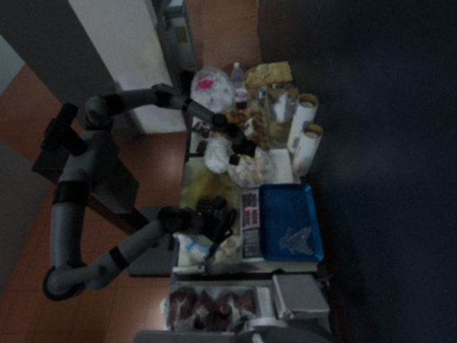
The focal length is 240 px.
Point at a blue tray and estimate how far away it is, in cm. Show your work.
Location: (295, 206)
Edge pixels: (289, 184), (292, 261)
Span in the image = sqrt((292 - 289)^2 + (261 - 184)^2) = 77 px
Physical span: about 32.2 cm
Depth = focal length * physical span / span in the image = 240 * 32.2 / 77 = 100.4 cm
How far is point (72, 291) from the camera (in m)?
0.58
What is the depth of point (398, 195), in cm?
54.3
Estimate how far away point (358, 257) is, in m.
0.75
